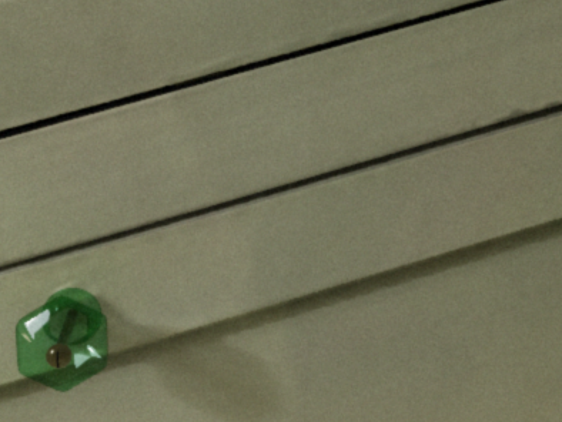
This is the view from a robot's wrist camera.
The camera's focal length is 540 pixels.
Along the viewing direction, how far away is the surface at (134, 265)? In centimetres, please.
The surface at (134, 265) sits about 19.8 centimetres away.
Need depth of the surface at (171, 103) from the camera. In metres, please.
0.187 metres or so.
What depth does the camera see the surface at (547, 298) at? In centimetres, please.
The surface at (547, 298) sits about 25.1 centimetres away.
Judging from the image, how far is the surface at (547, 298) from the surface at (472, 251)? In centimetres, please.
approx 4.2 centimetres
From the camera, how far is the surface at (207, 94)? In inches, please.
Around 7.4 inches.
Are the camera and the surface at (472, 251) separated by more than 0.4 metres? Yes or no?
no
